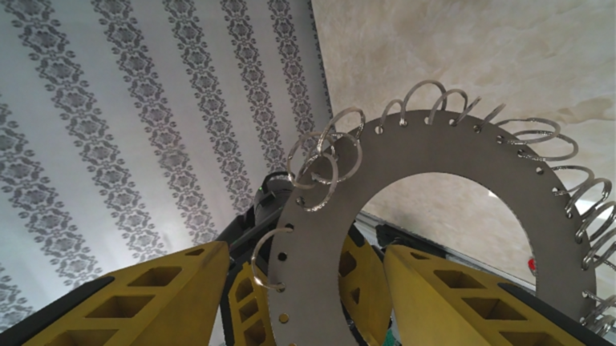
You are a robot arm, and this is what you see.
<question>How far apart are the jaw tips and the grey ring at 448,142?
(1) 19 centimetres
(2) 8 centimetres
(3) 12 centimetres
(4) 5 centimetres</question>
<answer>2</answer>
<question>left/right distance from the fingertips to the spot at pixel 225,231
(1) left by 9 centimetres
(2) right by 9 centimetres</question>
<answer>1</answer>
<question>What horizontal-and-vertical displacement aligns the gripper with the spot at pixel 434,96?
(1) right by 23 centimetres, up by 2 centimetres
(2) left by 23 centimetres, up by 2 centimetres</question>
<answer>1</answer>
